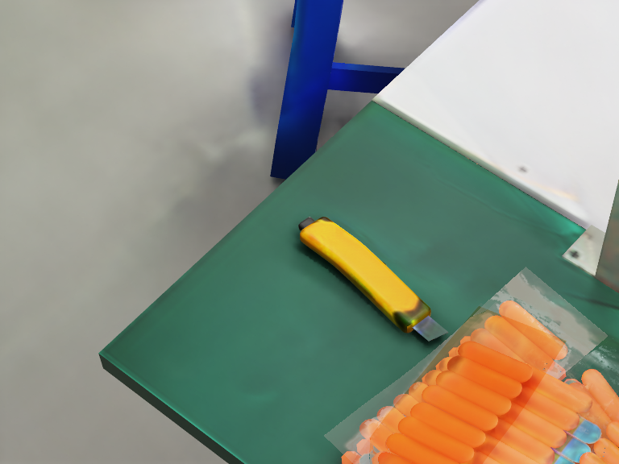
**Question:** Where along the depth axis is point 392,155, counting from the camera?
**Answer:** 131 cm

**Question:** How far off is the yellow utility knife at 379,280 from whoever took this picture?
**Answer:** 121 cm

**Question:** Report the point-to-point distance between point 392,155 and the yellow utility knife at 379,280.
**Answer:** 15 cm

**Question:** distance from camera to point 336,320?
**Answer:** 121 cm

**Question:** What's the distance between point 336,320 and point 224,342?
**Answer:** 9 cm

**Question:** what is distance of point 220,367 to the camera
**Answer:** 118 cm

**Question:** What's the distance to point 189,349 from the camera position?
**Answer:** 119 cm

